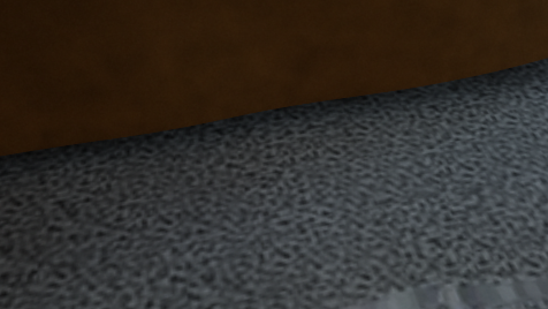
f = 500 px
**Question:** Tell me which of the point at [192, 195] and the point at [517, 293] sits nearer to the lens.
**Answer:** The point at [517, 293].

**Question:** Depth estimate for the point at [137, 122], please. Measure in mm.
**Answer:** Around 200 millimetres.

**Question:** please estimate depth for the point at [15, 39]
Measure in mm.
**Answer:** Around 164 millimetres.

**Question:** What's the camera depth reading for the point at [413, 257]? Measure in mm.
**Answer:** Around 176 millimetres.

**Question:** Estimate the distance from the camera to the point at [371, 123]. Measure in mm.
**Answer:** Around 217 millimetres.

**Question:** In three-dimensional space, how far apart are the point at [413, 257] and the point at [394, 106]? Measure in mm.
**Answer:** Around 75 millimetres.

